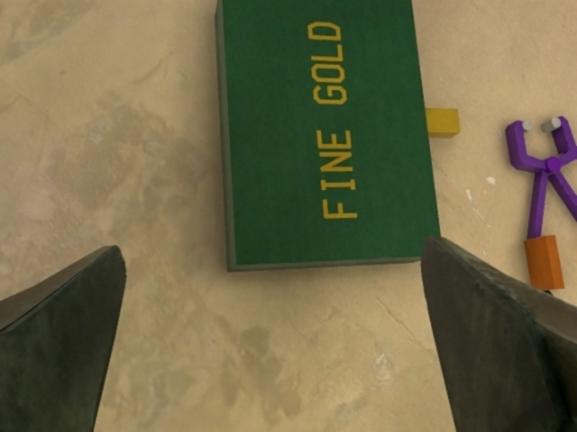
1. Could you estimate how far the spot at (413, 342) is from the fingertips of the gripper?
Around 23.7 centimetres to the spot at (413, 342).
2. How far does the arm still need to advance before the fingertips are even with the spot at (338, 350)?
I'd say 4.9 centimetres.
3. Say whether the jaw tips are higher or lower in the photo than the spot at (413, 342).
In the photo, the jaw tips appear higher than the spot at (413, 342).
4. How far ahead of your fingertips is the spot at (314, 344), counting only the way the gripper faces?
Still 5.1 centimetres.
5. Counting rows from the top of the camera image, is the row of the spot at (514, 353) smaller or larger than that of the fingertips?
The row number is larger for the spot at (514, 353).
